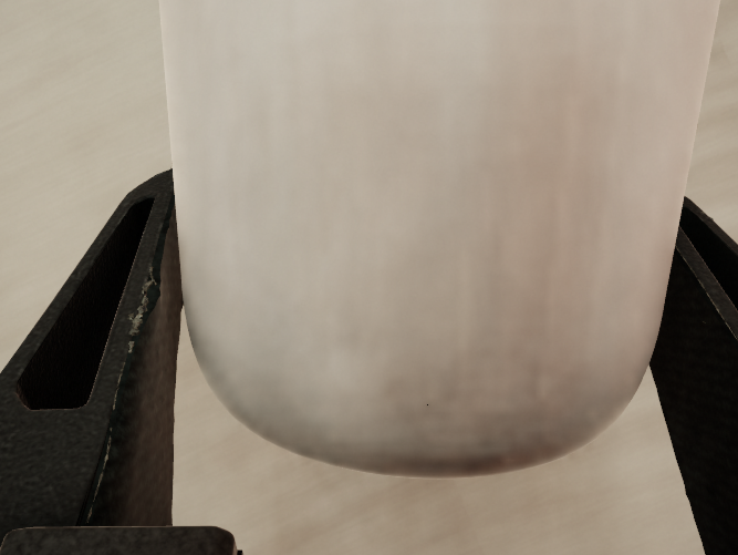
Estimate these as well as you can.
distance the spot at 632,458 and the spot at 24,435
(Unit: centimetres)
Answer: The spot at 24,435 lies at a distance from the spot at 632,458 of about 19.7 cm.
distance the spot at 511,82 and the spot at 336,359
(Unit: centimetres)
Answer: The spot at 336,359 lies at a distance from the spot at 511,82 of about 3.3 cm.
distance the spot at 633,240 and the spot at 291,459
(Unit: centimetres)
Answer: The spot at 291,459 lies at a distance from the spot at 633,240 of about 17.0 cm.
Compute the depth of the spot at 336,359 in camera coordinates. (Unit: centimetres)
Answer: Looking through the camera, the spot at 336,359 is about 7.6 cm away.
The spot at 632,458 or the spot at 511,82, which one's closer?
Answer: Of the spot at 511,82 and the spot at 632,458, the shallower in depth is the spot at 511,82.
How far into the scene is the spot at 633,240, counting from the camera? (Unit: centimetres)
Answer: The spot at 633,240 lies at roughly 7.8 cm from the camera.
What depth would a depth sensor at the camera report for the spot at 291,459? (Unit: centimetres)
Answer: The spot at 291,459 appears at a camera distance of 22.6 cm.
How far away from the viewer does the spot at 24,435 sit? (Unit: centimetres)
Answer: From the look of it, the spot at 24,435 is 7.1 cm from the camera.
